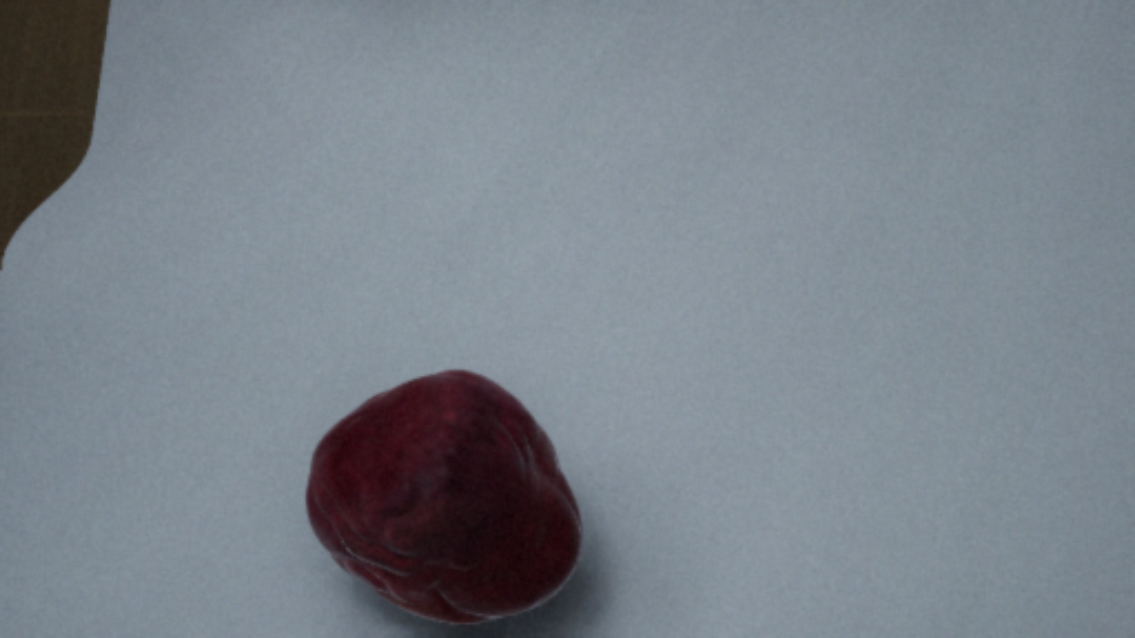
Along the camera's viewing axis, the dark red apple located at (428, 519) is 87.9 centimeters out.
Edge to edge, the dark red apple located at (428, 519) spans 7.4 centimeters.
